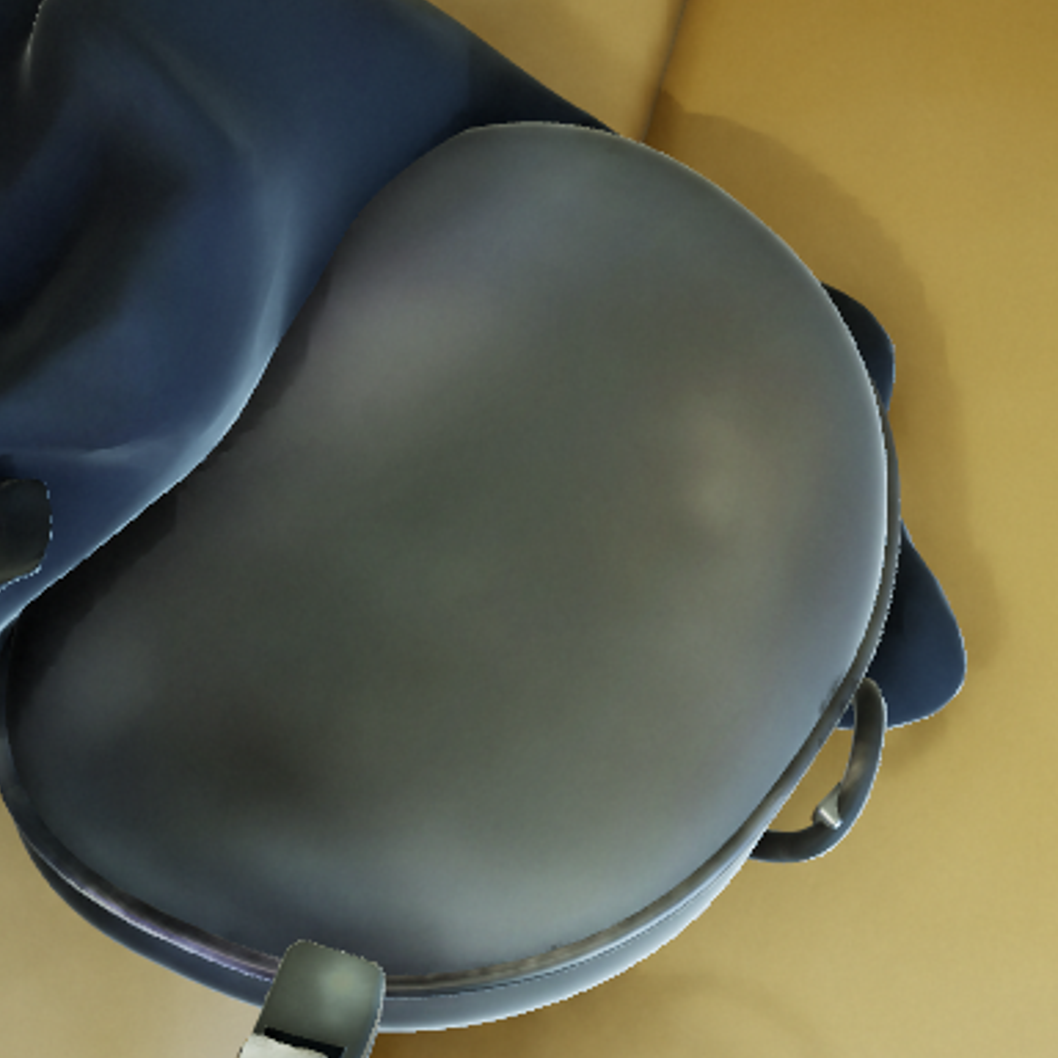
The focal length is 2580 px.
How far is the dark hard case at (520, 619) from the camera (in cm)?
63.2
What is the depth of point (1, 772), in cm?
59.7
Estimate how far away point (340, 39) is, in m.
0.624
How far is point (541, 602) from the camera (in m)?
0.611
